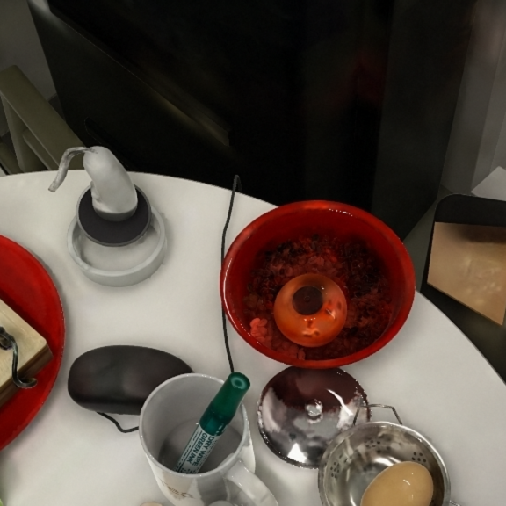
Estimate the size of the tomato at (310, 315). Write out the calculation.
Real span ~ 6.2 cm
Opposite edges: (310, 274), (310, 346)
Span in pixels = 346 - 274 = 72 px
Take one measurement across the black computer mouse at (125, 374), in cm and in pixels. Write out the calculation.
Real span ~ 7.6 cm
Opposite edges: (90, 411), (152, 348)
Span in pixels = sqrt((152 - 90)**2 + (411 - 348)**2) = 88 px
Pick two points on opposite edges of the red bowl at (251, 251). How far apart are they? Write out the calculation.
Real span ~ 16.2 cm
Opposite edges: (219, 284), (415, 284)
Span in pixels = 415 - 219 = 196 px
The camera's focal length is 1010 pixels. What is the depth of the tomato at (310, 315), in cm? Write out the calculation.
Distance = focal length * real span / span in pixels = 1010 * 6.2 / 72 = 87.0 cm
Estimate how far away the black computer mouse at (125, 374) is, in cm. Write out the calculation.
Distance = focal length * real span / span in pixels = 1010 * 7.6 / 88 = 87.2 cm
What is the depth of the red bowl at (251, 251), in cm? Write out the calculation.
Distance = focal length * real span / span in pixels = 1010 * 16.2 / 196 = 83.5 cm
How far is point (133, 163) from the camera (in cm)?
171.6
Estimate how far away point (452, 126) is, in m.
1.647
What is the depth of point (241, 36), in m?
1.165
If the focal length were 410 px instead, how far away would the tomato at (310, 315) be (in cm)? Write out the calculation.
Distance = focal length * real span / span in pixels = 410 * 6.2 / 72 = 35.3 cm
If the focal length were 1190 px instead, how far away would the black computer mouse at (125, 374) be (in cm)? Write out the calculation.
Distance = focal length * real span / span in pixels = 1190 * 7.6 / 88 = 102.8 cm
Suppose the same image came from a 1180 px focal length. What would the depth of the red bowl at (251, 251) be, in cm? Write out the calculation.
Distance = focal length * real span / span in pixels = 1180 * 16.2 / 196 = 97.5 cm
